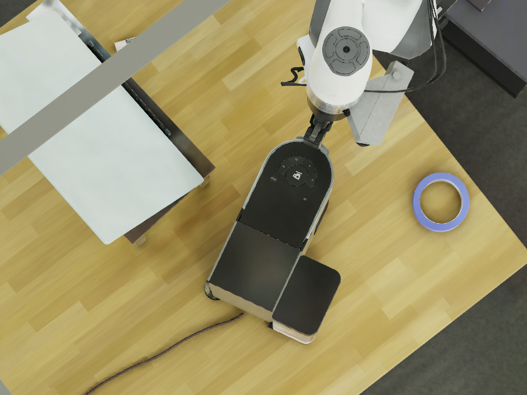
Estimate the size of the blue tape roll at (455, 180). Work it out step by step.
True span ≈ 10.4 cm
Edges: (440, 172), (440, 231)
Apparent span = 231 − 172 = 59 px
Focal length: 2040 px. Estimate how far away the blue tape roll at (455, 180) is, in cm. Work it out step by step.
Distance = focal length × true span / apparent span = 2040 × 10.4 / 59 = 359.6 cm
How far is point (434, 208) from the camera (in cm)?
360.0
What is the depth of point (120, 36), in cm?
362.0
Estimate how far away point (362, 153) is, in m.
3.61
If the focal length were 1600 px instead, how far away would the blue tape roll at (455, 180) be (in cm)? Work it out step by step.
Distance = focal length × true span / apparent span = 1600 × 10.4 / 59 = 282.0 cm
